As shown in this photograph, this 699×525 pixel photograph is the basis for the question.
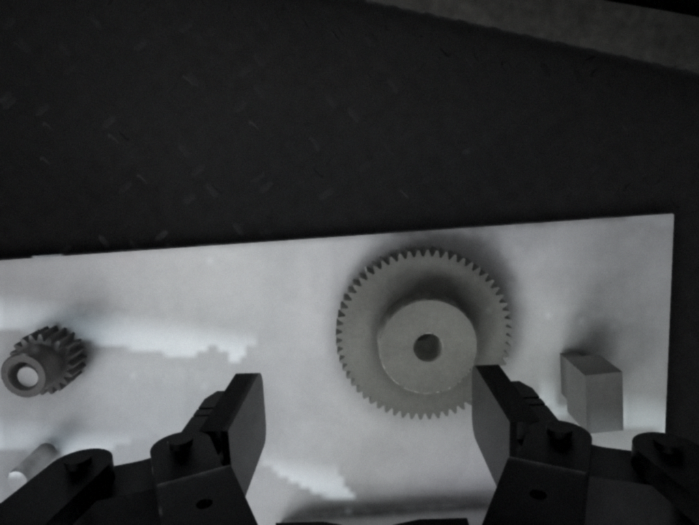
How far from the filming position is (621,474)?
9.9 centimetres

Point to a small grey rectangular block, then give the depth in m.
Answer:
(600, 407), 0.173 m

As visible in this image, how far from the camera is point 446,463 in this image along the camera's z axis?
205 millimetres

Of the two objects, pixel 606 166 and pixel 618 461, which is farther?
pixel 606 166

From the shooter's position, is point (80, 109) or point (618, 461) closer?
point (618, 461)

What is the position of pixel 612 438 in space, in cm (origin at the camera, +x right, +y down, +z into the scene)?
(10.3, 6.8, 20.4)

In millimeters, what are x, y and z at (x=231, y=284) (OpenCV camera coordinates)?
(-44, 8, 192)

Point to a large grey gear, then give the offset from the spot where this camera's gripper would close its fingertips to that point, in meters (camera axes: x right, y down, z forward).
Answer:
(439,372), offset (0.025, -0.003, 0.026)

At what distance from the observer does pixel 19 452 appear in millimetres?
204

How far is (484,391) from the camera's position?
0.136 meters

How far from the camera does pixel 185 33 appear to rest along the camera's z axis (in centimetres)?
18.0

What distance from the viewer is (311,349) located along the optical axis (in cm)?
19.7

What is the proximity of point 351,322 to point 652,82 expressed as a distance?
13.5 cm

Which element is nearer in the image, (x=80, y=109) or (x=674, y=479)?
(x=674, y=479)

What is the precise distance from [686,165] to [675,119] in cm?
1.7

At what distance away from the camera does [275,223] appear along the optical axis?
0.634 ft

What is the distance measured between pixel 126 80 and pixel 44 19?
1.31 inches

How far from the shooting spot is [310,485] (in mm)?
207

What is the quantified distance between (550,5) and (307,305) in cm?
93.8

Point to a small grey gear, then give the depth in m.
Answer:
(66,364), 0.187 m
